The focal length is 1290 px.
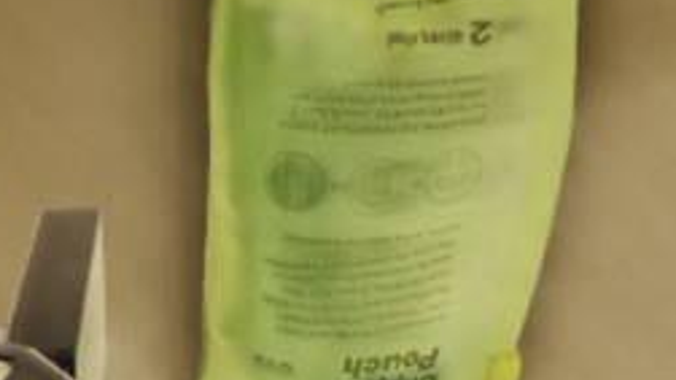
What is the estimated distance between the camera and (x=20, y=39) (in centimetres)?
21.6

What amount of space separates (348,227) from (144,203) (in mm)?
42

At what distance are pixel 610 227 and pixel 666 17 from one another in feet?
0.13

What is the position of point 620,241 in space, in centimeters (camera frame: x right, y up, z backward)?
(5.2, -0.9, -24.4)

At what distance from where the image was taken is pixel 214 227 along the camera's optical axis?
0.733 ft

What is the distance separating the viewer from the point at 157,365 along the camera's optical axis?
0.25 metres

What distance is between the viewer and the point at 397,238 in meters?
0.22

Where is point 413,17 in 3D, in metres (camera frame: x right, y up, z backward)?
(0.012, 0.027, -0.206)

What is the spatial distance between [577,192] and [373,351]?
4.8 cm

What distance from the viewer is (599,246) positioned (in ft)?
0.80

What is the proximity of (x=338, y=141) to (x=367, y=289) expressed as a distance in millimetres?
28

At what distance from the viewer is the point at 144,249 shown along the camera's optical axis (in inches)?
9.28

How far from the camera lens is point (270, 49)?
20.1 centimetres

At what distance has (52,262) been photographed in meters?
0.14
